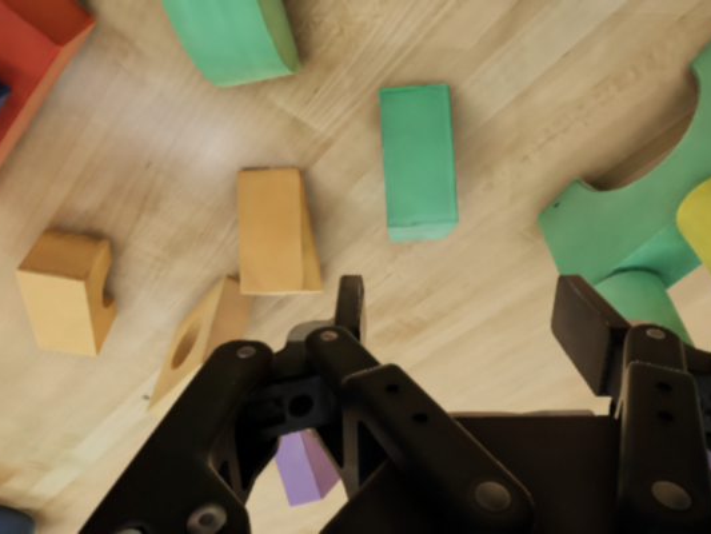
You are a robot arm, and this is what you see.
Prompt: What distance is the orange arch block near x=78, y=323 from the camera at in metres? A rough figure will do. Digits only.
Response: 0.32

Prompt: Could you estimate how far the orange triangle block near x=279, y=231 is from the camera in metres? A rough figure will do. Digits only.
Response: 0.28

Prompt: Let me know how far beyond the spot at pixel x=567, y=67 the spot at pixel x=250, y=315 sits along the viewing direction. Answer in metres. A rough figure will do. Digits only.
Response: 0.13

